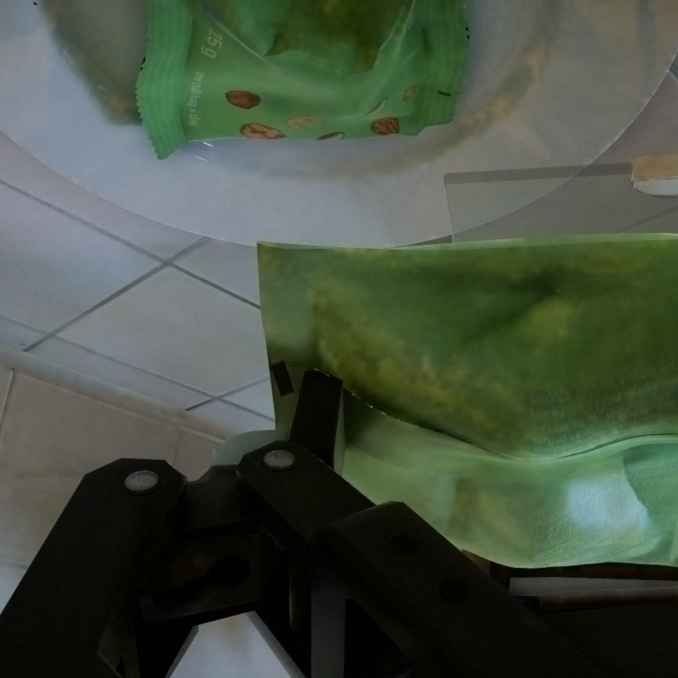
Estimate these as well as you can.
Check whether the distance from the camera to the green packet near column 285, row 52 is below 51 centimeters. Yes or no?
Yes.
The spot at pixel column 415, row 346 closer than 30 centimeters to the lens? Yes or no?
Yes.
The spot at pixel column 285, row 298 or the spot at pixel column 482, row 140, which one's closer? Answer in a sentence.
The spot at pixel column 285, row 298 is closer.
